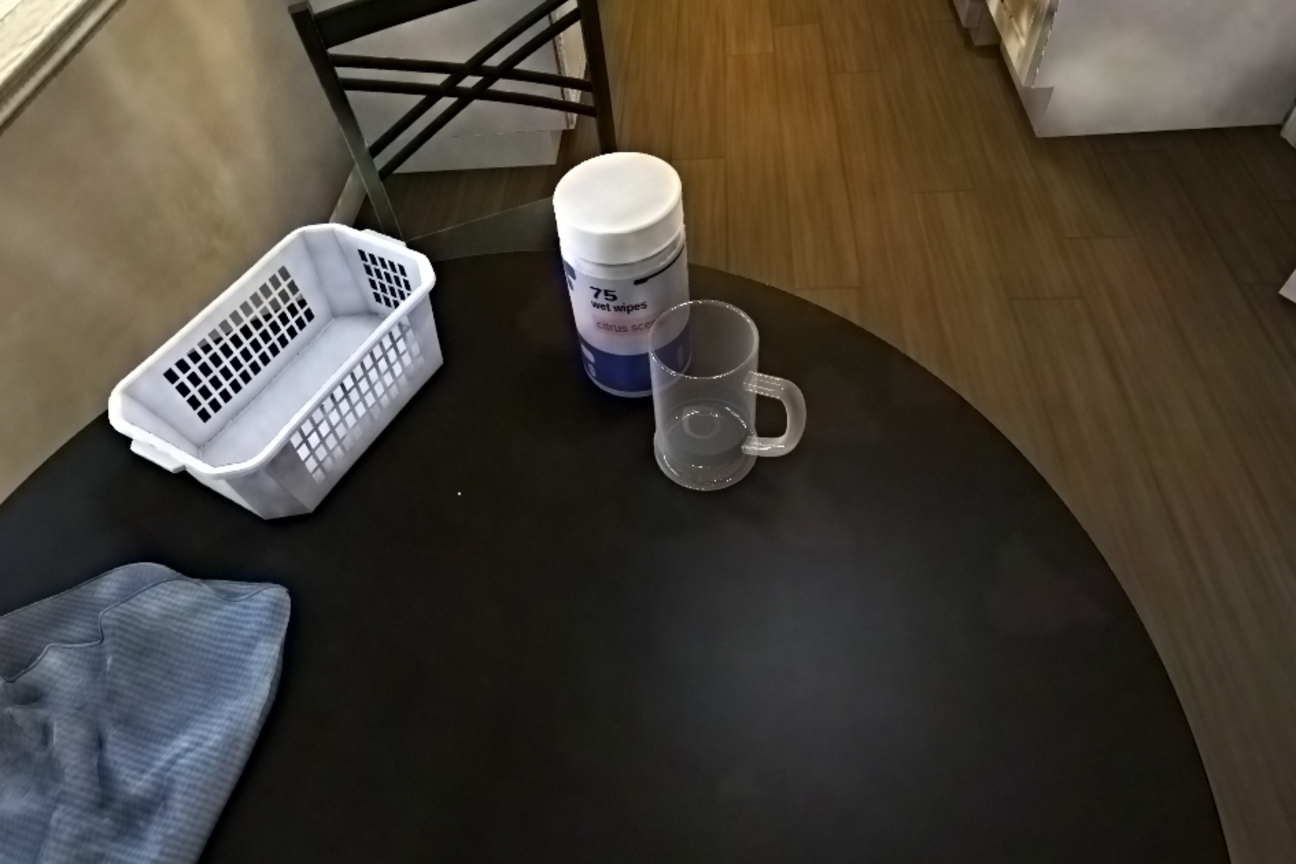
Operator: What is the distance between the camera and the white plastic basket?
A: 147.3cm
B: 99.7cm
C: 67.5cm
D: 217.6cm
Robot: C
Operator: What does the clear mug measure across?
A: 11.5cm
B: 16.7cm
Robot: A
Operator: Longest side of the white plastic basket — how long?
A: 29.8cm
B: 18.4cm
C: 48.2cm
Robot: A
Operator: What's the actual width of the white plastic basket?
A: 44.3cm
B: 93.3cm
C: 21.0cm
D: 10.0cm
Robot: C
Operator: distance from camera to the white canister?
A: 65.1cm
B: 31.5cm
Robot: A
